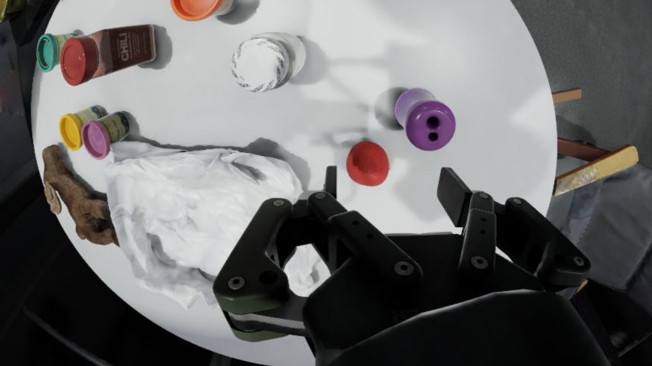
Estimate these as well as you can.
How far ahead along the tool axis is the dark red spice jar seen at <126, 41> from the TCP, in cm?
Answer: 5.8 cm.
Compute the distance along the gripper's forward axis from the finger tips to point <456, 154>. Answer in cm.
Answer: About 11.8 cm along the axis.
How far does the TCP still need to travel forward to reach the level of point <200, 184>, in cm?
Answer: 8.1 cm more.
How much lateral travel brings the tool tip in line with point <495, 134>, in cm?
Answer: Maybe 15.0 cm right.
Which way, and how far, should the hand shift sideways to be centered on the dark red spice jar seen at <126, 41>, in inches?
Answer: It comes to 9.2 in left.
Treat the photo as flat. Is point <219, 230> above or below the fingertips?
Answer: In the photo, point <219, 230> is below the fingertips.
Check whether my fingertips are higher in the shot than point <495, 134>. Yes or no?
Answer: No.
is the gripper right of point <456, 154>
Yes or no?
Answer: no
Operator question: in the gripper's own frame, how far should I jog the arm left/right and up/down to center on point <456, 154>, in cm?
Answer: It's 10.3 cm right and 2.7 cm down in the gripper's frame.
